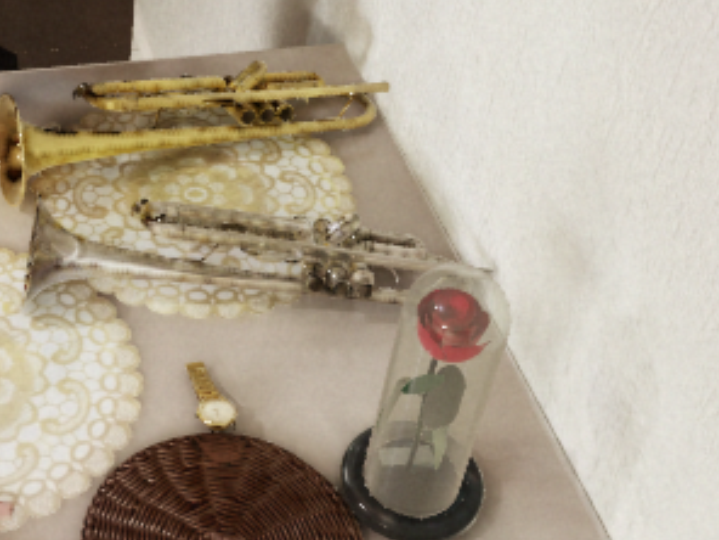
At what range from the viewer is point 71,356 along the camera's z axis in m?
1.383

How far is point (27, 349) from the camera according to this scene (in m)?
1.380

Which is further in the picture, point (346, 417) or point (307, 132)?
point (307, 132)

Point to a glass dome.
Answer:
(404, 533)

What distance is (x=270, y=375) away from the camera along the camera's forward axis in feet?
4.630

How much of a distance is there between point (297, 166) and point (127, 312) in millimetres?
307

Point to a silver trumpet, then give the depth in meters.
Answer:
[389,251], 1.514 meters

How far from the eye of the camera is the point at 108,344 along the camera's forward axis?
4.601 ft

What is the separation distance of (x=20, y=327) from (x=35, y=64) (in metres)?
1.588

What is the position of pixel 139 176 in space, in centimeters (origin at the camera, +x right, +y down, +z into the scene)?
(-24.8, -10.5, 158.5)

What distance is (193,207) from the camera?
1.471 metres

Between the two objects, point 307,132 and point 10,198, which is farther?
point 307,132

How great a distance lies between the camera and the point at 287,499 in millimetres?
1300

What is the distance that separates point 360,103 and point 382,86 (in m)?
0.059

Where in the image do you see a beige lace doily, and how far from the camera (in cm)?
(35, 429), 131.4 cm

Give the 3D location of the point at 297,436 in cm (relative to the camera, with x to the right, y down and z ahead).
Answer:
(-6.0, 15.9, 136.3)

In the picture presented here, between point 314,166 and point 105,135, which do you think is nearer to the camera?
point 105,135

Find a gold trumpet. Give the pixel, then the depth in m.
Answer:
(32,149), 1.474 m

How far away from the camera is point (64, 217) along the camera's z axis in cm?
151.9

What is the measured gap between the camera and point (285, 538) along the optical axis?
4.169 ft

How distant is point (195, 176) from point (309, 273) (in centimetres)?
23.6
